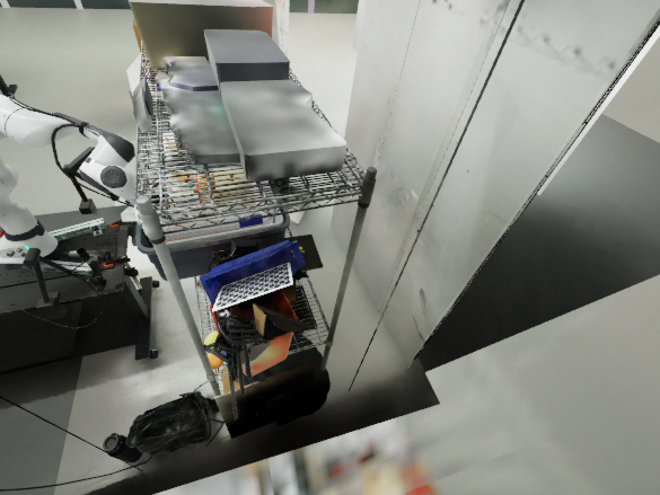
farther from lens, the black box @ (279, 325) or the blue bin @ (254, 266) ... The blue bin
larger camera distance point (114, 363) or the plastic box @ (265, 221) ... Point (114, 363)
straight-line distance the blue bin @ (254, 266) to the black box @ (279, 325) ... 0.30 metres
